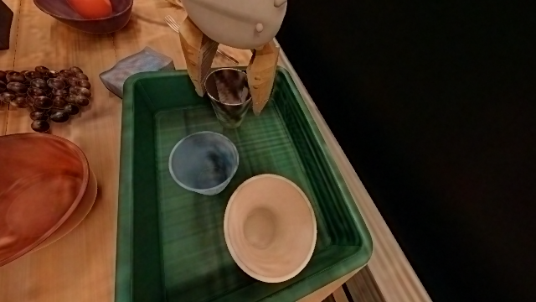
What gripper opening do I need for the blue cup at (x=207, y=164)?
78 millimetres
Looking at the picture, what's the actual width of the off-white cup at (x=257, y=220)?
Around 87 millimetres, I'd say.
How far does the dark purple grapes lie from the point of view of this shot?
Roughly 299 millimetres.
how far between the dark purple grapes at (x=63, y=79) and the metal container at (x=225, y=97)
Just about 284 millimetres.
